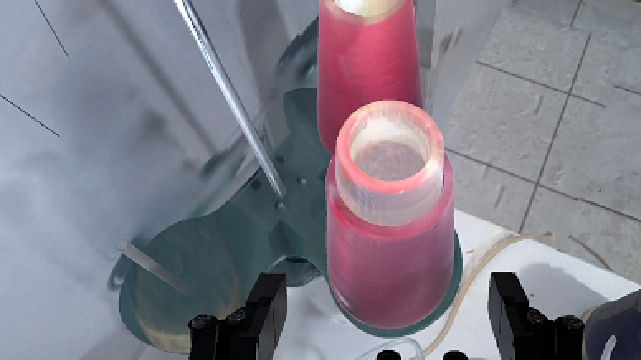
<question>whats the distance to the large red thread cone seen at <392, 159> from the gripper fingers</question>
<answer>The straight-line distance between the gripper tips and the large red thread cone seen at <392, 159> is 80 millimetres.</answer>
<question>how much to nudge the hand left or right for the point at <322, 40></question>
<answer>Laterally, the point at <322, 40> lies away from the gripper tips by 38 millimetres to the left.</answer>
<question>Am I, at my fingertips, closer than 100 millimetres to the point at <326, 71>? Write 1 for yes and 0 for no.</question>
<answer>0</answer>
<question>How far forward until the jaws are level with the point at <251, 265>?</question>
<answer>The gripper's remaining advance to be level with the point at <251, 265> is 160 millimetres.</answer>
<question>What distance separates the point at <322, 40> from the camera?</question>
<answer>Along the camera's viewing axis, the point at <322, 40> is 288 millimetres out.</answer>
<question>Find the gripper-frame vertical offset from the pointing axis to the point at <322, 40>.</question>
<answer>On the wrist cam picture, the point at <322, 40> is away from where the fingers aim, vertically, by 72 millimetres up.</answer>
